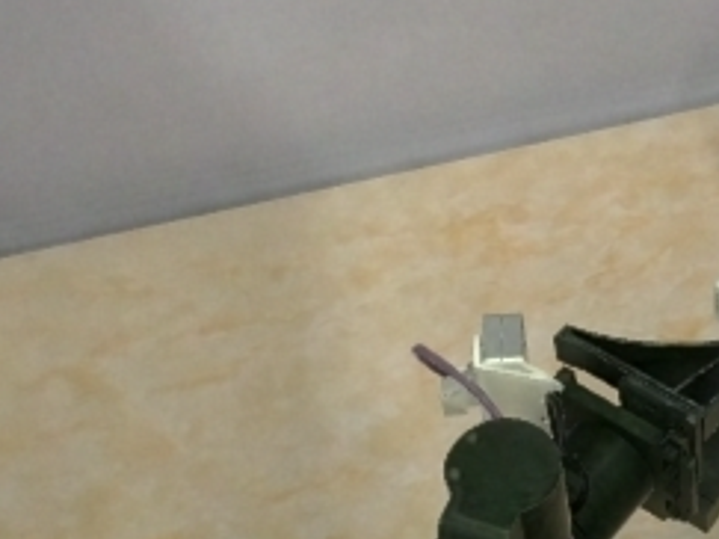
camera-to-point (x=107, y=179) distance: 127.0 centimeters.
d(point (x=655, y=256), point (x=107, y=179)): 48.3 centimeters.
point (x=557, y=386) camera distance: 76.7 centimeters.
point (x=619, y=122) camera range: 129.1 centimeters.
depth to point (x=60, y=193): 127.7 centimeters.
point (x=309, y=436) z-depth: 107.8 centimeters.
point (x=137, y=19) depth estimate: 115.1 centimeters.
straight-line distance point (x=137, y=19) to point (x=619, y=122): 44.2 centimeters.
